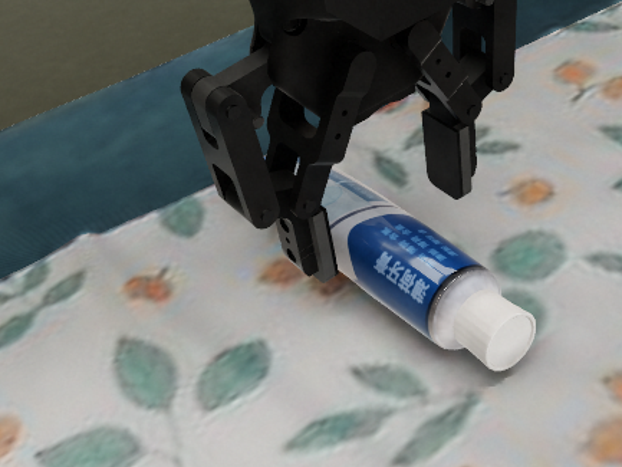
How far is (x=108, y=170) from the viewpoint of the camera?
0.563m

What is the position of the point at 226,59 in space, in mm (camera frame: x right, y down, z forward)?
(-52, -106, 633)

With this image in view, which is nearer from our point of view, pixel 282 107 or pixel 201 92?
pixel 201 92

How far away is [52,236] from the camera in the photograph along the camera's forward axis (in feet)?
1.729

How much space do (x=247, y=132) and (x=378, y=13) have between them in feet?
0.304

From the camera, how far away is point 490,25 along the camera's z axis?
40.3 centimetres

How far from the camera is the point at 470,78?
0.420 metres

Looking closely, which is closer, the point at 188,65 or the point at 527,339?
the point at 527,339

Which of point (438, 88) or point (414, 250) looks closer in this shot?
point (438, 88)

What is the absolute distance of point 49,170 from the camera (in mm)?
572

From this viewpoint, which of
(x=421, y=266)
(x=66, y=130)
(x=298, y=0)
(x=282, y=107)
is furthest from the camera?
(x=66, y=130)

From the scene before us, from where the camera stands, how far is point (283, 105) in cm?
39.0

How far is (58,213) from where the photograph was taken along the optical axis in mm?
541

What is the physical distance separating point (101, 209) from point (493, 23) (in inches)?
9.28

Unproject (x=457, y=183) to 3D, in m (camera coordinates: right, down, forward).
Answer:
(0.062, -0.021, 0.438)

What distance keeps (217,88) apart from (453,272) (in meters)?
0.123

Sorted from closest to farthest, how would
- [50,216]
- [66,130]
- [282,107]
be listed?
[282,107] < [50,216] < [66,130]

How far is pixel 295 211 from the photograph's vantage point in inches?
15.19

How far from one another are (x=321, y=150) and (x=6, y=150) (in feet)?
0.932

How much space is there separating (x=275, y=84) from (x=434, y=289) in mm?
107

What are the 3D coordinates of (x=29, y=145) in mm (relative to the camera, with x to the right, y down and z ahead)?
(-160, -50, 593)

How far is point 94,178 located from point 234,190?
0.197 meters

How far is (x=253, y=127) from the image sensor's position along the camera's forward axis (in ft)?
1.161
